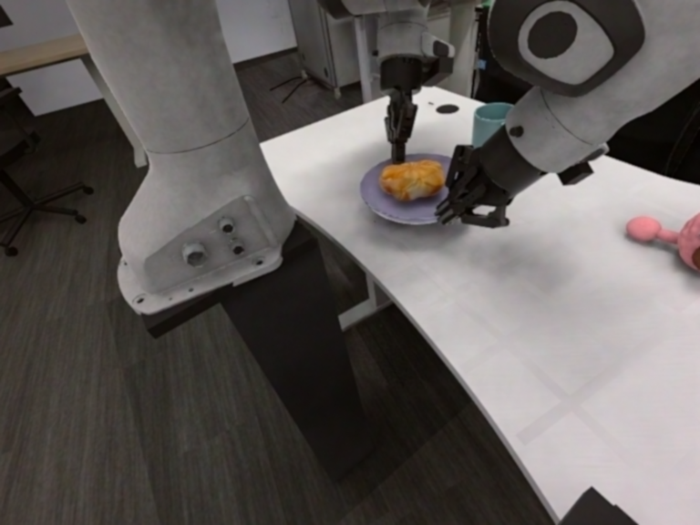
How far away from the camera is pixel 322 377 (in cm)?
63.6

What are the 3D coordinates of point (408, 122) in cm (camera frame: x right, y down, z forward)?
(10.0, -23.9, 60.5)

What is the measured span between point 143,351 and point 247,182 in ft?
4.224

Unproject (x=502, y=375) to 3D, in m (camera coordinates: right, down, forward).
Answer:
(0.171, 0.126, 0.398)

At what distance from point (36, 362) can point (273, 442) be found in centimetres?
108.2

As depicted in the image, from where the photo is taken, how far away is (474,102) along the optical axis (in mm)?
915

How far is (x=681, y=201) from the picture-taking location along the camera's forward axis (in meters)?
0.554

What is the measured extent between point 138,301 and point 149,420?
3.286 feet

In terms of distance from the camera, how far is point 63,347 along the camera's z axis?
56.59 inches

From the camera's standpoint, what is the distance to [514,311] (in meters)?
0.454

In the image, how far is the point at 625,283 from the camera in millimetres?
462

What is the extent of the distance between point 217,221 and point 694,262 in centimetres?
55.6

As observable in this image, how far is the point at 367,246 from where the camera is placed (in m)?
0.580

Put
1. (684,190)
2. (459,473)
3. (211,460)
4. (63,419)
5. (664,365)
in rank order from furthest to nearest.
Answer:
(63,419)
(211,460)
(459,473)
(684,190)
(664,365)

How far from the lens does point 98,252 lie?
1878 mm

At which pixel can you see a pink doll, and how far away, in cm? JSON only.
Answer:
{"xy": [649, 231], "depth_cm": 48.9}

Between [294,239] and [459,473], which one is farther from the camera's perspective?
[459,473]

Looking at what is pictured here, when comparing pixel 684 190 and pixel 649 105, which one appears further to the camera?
pixel 684 190
